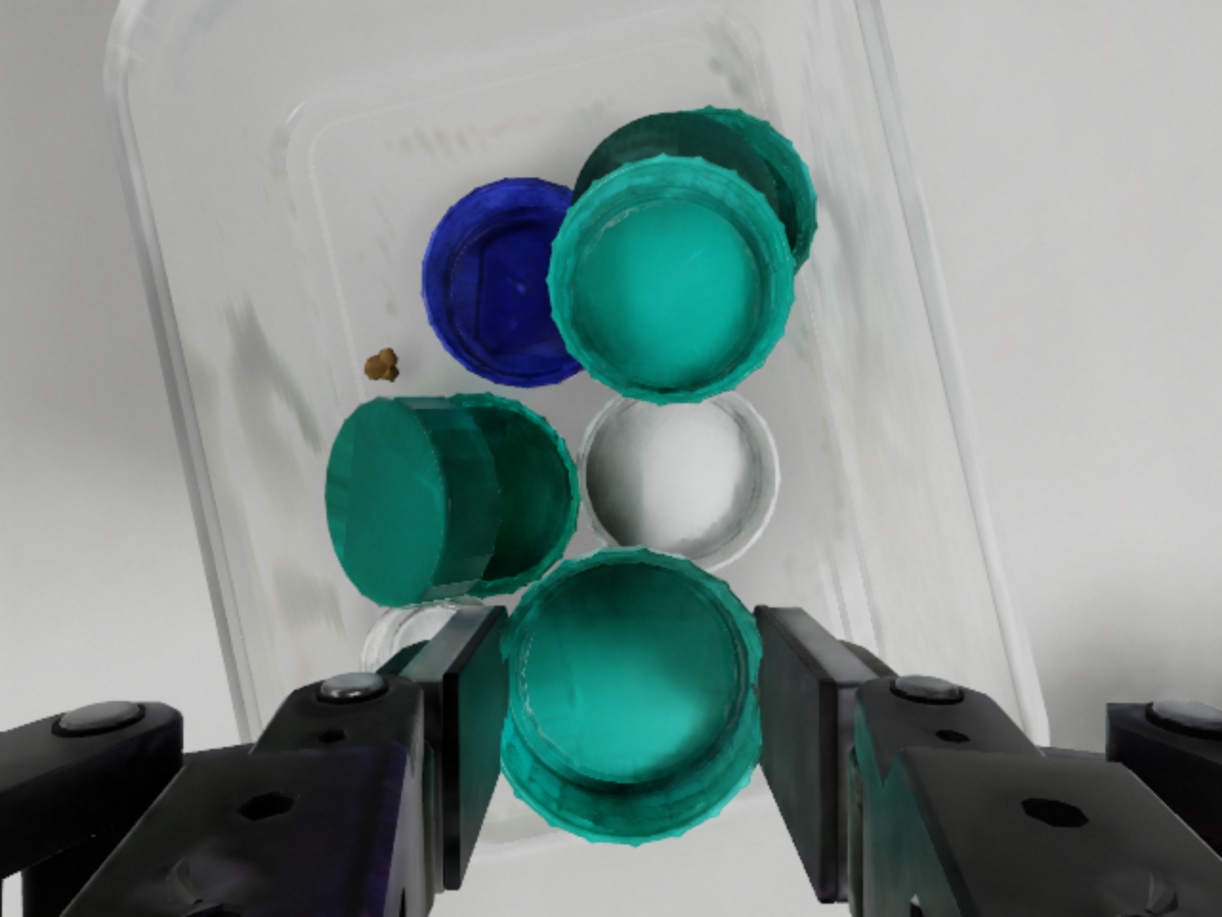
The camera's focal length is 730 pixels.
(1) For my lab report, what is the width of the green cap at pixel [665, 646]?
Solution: Close to 3.7 centimeters.
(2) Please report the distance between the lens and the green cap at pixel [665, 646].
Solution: Looks like 11.2 centimeters.
